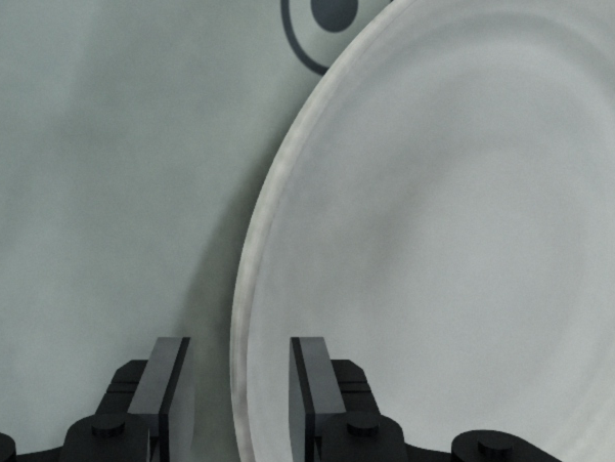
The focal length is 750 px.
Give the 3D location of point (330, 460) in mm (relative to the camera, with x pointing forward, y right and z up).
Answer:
(104, 3, -32)

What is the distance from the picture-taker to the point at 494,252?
0.234 m

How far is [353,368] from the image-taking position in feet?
0.482

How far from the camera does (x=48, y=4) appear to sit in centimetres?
15.6

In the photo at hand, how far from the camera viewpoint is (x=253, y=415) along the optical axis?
0.185m

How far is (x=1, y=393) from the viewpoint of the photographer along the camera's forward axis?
16.7 cm

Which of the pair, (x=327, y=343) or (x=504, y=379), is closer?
(x=327, y=343)

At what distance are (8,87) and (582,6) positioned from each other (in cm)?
16.0

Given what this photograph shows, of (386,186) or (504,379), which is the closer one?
(386,186)

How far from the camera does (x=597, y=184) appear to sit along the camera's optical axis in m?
0.253

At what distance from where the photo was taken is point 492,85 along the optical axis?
0.220m

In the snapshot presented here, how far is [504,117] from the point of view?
0.225 meters

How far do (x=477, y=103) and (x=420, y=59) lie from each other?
0.025m

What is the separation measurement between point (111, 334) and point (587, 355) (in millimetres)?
173

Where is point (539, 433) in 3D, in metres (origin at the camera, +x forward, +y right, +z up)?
(0.263, 0.080, -0.070)

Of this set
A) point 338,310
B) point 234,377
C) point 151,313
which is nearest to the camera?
point 234,377

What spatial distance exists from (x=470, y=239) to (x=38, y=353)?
12.7 centimetres

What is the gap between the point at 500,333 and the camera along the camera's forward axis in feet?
0.796

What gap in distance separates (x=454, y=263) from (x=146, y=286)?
94mm

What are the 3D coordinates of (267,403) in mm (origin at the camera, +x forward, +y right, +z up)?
(196, -10, -45)

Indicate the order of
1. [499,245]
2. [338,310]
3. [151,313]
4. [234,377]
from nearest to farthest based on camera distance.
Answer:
1. [234,377]
2. [151,313]
3. [338,310]
4. [499,245]

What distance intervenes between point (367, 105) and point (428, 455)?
10.5 centimetres

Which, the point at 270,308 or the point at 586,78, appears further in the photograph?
the point at 586,78
